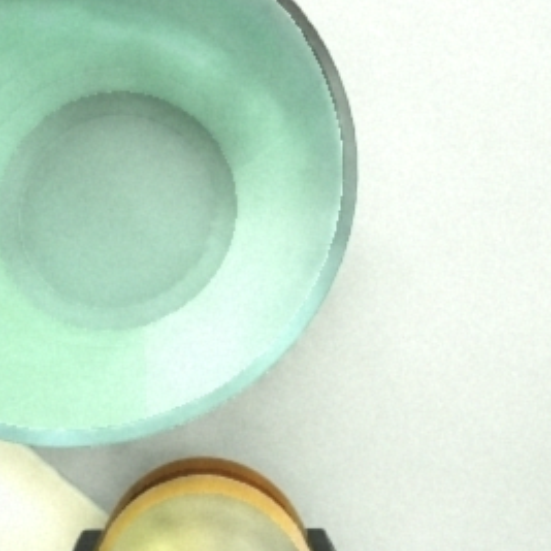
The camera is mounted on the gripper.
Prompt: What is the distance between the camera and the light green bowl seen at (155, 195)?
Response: roughly 8.8 in

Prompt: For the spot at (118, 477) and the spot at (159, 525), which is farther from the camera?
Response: the spot at (118, 477)

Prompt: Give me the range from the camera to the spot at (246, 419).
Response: roughly 8.7 in

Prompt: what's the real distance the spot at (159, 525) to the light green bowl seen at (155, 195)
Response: roughly 5.0 in

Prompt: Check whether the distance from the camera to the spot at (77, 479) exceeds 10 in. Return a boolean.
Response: false

